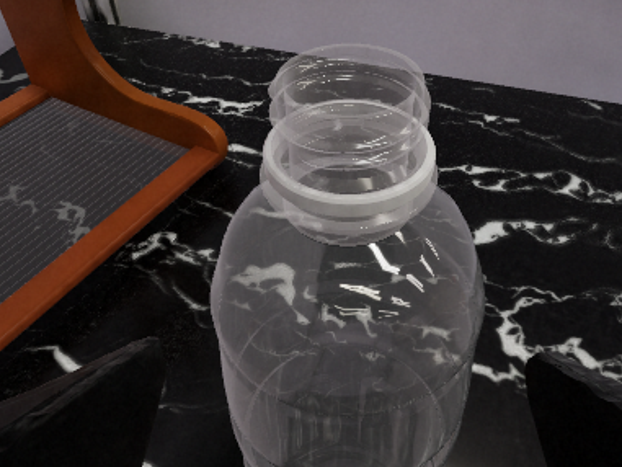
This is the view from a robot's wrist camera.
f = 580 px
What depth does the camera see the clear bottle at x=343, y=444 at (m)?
Roughly 0.119 m from the viewpoint.
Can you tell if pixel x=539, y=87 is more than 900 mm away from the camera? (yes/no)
no
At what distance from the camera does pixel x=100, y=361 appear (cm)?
About 11.9 cm.
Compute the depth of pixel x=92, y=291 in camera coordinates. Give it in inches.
That's 13.4 in.
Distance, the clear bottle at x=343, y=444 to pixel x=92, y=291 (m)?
Somewhere around 0.260 m.
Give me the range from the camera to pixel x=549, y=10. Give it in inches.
It's about 19.4 in away.
